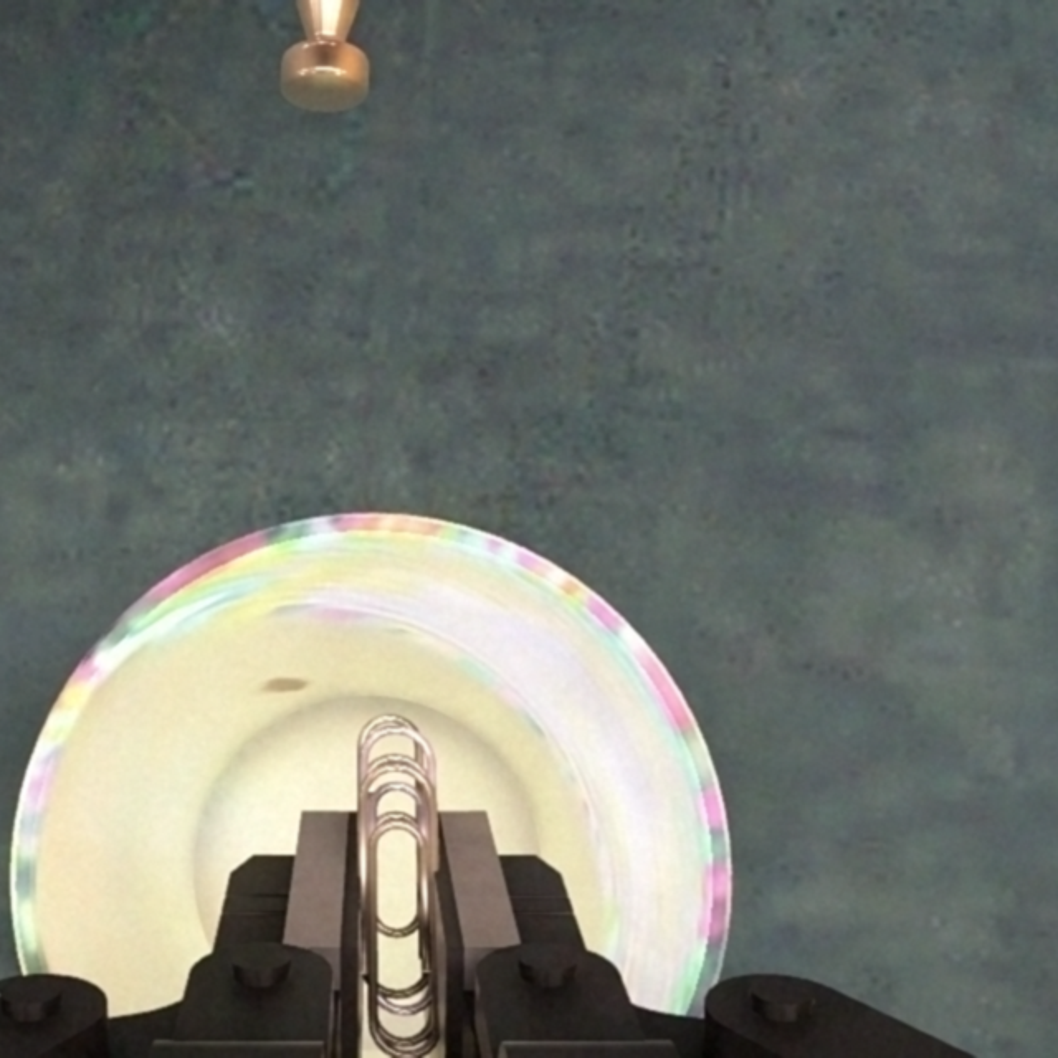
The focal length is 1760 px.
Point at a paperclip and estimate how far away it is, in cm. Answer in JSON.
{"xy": [367, 915], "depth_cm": 16.7}
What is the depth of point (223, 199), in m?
0.30
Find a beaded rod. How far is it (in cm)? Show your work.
Position in the image: (329, 76)
Opposite edges: (282, 56), (366, 56)
Apparent size = 366 - 282 = 84 px
Physical size: about 1.1 cm
Distance = focal length * physical size / apparent size = 1760 * 1.1 / 84 = 23.0 cm
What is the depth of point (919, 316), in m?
0.29
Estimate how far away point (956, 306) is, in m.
0.29
